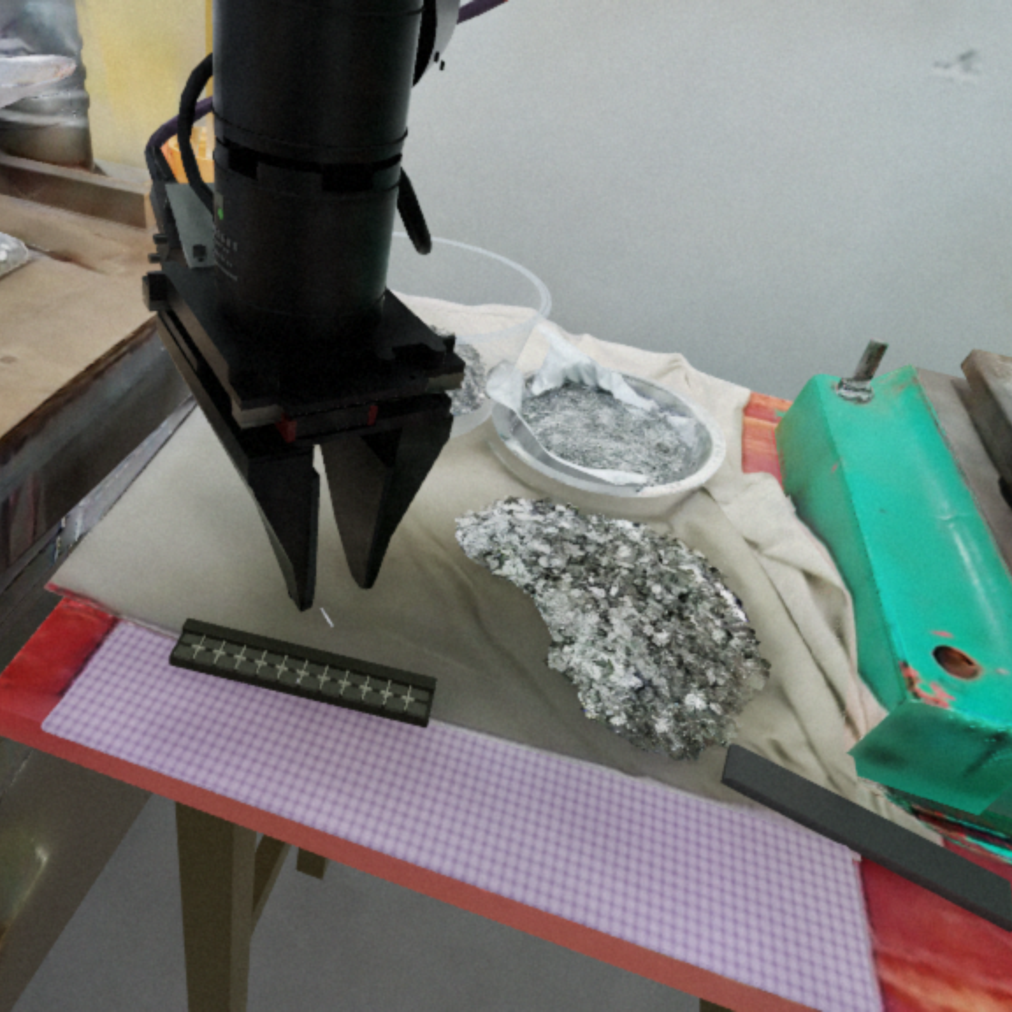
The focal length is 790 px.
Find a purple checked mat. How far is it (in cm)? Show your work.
Pixel: (137, 712)
Endpoints: (93, 664), (864, 939)
Apparent span = √((864 − 93)² + (939 − 664)²) = 819 px
Actual span ≈ 26.2 cm
Distance from the camera = focal length × actual span ÷ apparent span = 790 × 26.2 ÷ 819 = 25.3 cm
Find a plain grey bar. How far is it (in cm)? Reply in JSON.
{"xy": [773, 789], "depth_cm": 27.2}
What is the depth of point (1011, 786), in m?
0.28
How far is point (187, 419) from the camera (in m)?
0.40
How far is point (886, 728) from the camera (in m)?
0.27
